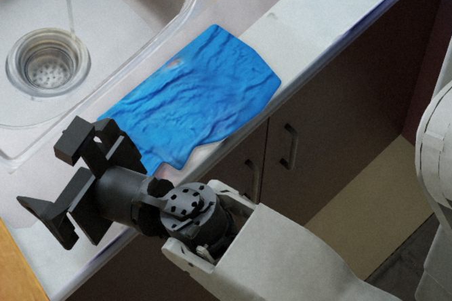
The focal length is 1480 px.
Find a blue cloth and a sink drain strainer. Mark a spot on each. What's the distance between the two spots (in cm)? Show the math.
Blue cloth: at (179, 116), depth ≈ 177.0 cm
Sink drain strainer: at (42, 63), depth ≈ 205.3 cm
Offset across the image ≈ 21.7 cm
Depth offset = 205.3 − 177.0 = 28.3 cm
Total distance = √(offset across the image² + depth offset²) = √(21.7² + 28.3²) = 35.7 cm
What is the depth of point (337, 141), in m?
2.239
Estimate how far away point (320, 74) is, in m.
1.939
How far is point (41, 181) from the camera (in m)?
1.727
